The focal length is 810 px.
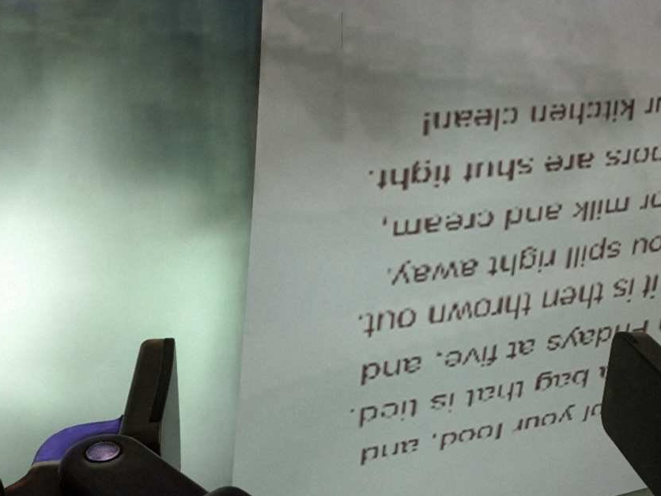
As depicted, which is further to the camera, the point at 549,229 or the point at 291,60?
the point at 549,229

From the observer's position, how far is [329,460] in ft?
0.780

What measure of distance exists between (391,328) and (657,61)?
4.19 inches

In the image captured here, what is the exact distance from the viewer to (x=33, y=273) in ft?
0.648

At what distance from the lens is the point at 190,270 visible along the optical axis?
209 millimetres

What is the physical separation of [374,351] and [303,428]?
3.0 cm

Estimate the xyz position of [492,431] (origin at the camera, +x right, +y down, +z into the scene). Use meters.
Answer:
(0.051, 0.057, 0.253)

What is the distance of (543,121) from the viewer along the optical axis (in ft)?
0.735

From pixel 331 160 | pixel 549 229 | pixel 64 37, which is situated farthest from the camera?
pixel 549 229

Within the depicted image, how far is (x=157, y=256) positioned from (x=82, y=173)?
0.092ft

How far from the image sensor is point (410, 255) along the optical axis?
0.223 metres

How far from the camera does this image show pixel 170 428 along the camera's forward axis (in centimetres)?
13.3

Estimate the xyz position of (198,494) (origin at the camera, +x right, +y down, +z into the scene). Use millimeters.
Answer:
(-17, 31, 101)

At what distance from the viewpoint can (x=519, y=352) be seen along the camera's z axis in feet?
0.805

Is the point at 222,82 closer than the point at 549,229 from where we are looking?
Yes

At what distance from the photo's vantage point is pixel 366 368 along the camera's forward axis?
0.231 meters

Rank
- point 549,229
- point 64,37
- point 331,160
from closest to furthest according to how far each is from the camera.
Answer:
point 64,37
point 331,160
point 549,229

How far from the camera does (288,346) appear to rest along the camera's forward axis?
0.725ft

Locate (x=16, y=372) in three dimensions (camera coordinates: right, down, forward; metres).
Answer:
(-0.080, 0.032, 0.204)

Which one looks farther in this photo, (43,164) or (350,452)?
(350,452)

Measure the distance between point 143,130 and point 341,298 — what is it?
2.72 inches

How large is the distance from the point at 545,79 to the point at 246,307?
10.2 centimetres

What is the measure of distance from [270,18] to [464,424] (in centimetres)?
13.4
